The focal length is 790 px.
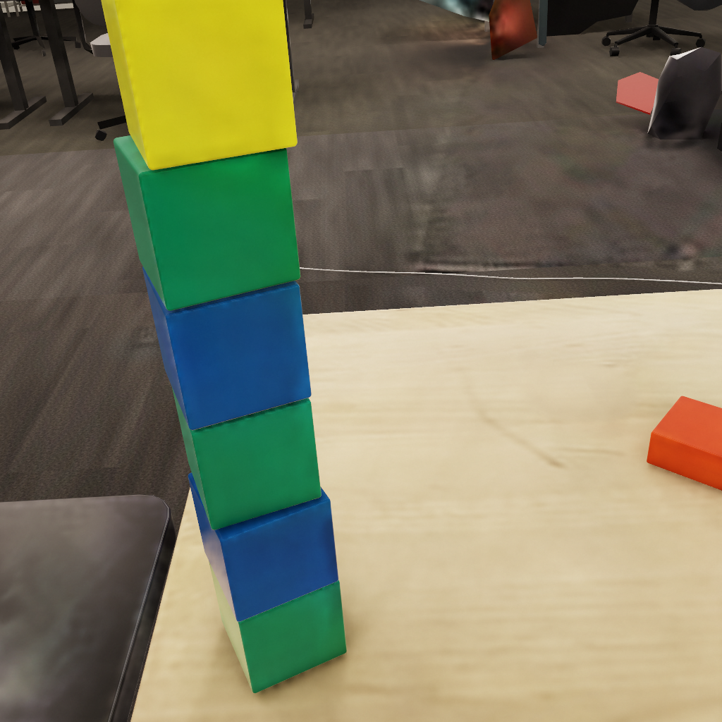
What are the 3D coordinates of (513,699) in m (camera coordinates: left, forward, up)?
(-0.042, 0.216, -0.092)

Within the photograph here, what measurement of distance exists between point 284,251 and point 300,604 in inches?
3.94

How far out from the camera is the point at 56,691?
1.149 ft

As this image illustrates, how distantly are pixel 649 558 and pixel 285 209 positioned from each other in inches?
6.81

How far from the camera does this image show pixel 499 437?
0.32 meters

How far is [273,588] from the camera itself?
206mm

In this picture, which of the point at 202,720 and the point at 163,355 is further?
the point at 202,720

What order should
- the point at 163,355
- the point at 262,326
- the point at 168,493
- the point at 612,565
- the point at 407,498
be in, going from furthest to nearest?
the point at 168,493 → the point at 407,498 → the point at 612,565 → the point at 163,355 → the point at 262,326

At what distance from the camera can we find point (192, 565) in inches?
10.48

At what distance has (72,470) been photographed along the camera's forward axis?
174.5 centimetres

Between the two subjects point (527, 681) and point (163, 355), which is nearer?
point (163, 355)

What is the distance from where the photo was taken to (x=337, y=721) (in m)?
0.21

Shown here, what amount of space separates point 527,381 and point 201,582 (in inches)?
6.61

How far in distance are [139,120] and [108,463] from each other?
1.72m

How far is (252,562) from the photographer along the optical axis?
198 millimetres

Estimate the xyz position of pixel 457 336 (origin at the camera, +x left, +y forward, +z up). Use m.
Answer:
(-0.047, 0.387, 0.012)

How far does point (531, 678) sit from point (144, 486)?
1557mm

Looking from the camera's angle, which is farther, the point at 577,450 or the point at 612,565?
the point at 577,450

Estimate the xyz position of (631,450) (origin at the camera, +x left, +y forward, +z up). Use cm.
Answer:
(-10.4, 30.5, -3.4)

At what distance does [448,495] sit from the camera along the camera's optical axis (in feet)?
0.95

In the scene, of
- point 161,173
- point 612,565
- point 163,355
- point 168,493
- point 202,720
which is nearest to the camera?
point 161,173

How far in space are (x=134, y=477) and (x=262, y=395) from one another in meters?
1.62

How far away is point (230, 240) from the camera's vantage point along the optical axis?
161 mm
